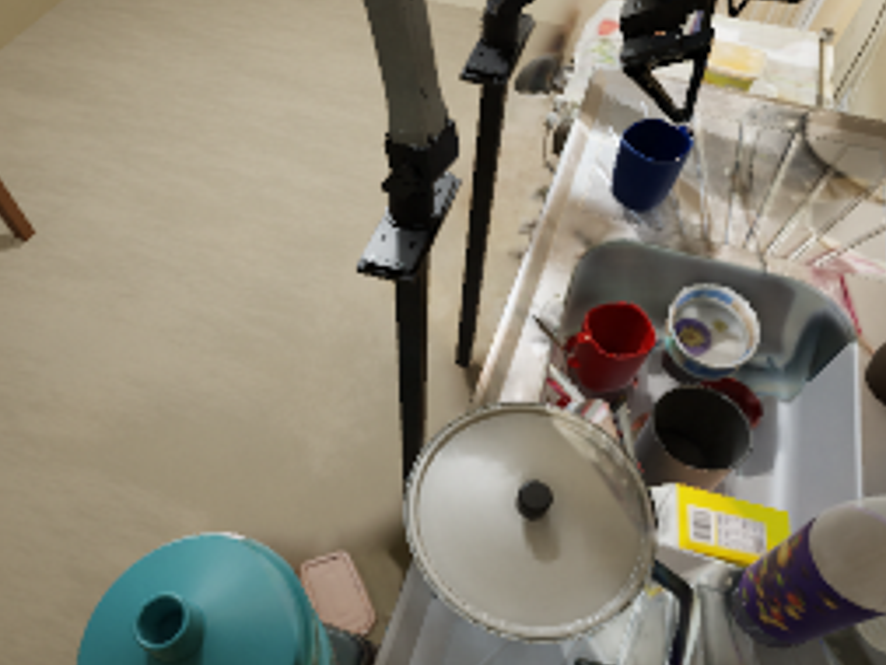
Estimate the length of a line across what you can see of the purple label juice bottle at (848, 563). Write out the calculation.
Real size ≈ 8.4 cm
Opposite edges: (828, 508), (868, 619)
Size in the image = √((868 - 828)² + (619 - 508)²) = 118 px
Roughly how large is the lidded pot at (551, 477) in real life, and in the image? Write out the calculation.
Real size ≈ 18.7 cm
Opposite edges: (410, 521), (654, 521)
Size in the image = 654 - 410 = 244 px
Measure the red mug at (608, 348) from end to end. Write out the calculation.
Real size ≈ 12.9 cm
Opposite edges: (582, 384), (639, 308)
Size in the image = √((639 - 582)² + (384 - 308)²) = 95 px
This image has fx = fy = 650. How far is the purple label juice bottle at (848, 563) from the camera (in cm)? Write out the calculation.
Depth = focal length × real size / size in the image = 650 × 8.4 / 118 = 46.3 cm
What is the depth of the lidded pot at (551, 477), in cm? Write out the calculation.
Depth = focal length × real size / size in the image = 650 × 18.7 / 244 = 49.8 cm
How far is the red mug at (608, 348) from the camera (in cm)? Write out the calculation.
Depth = focal length × real size / size in the image = 650 × 12.9 / 95 = 88.3 cm
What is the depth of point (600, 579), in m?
0.472
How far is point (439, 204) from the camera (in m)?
0.899
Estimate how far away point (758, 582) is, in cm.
56.1
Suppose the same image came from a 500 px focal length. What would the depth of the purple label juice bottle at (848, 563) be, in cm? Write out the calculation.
Depth = focal length × real size / size in the image = 500 × 8.4 / 118 = 35.6 cm
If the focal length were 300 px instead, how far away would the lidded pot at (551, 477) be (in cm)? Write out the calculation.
Depth = focal length × real size / size in the image = 300 × 18.7 / 244 = 23.0 cm
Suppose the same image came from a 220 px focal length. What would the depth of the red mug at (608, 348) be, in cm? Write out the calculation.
Depth = focal length × real size / size in the image = 220 × 12.9 / 95 = 29.9 cm
